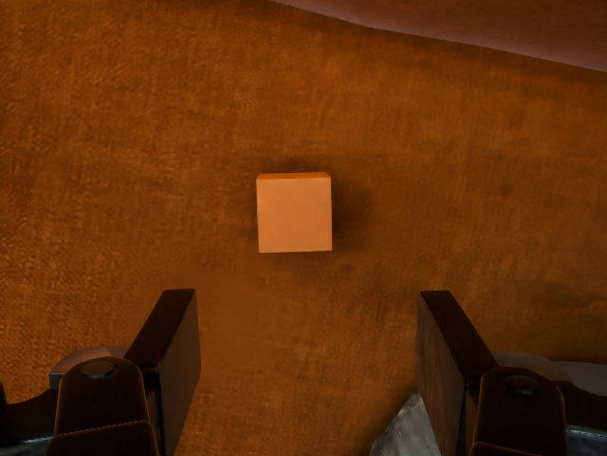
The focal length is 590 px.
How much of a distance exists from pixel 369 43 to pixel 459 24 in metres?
0.073

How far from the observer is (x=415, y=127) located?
8.80 inches

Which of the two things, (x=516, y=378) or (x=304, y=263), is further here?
(x=304, y=263)

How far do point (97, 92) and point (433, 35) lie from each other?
0.124m

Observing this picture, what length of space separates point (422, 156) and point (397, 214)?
2.4cm

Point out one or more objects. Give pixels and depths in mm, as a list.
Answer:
- small orange block (295, 225): 201 mm

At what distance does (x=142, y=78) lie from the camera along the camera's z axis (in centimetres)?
22.0

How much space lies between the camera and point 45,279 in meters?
0.230

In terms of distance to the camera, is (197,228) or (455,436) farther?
(197,228)

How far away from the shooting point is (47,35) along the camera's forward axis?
0.711 feet

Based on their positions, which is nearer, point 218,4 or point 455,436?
point 455,436

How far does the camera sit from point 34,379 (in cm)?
23.9

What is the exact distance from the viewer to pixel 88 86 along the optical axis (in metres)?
0.219

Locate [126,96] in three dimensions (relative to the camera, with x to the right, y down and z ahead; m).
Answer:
(-0.066, -0.049, 0.220)

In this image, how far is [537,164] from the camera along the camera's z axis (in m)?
0.225

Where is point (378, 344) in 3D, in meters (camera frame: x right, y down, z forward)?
(0.030, 0.046, 0.237)

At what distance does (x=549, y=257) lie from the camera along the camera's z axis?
230mm

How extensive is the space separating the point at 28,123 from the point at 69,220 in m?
0.039
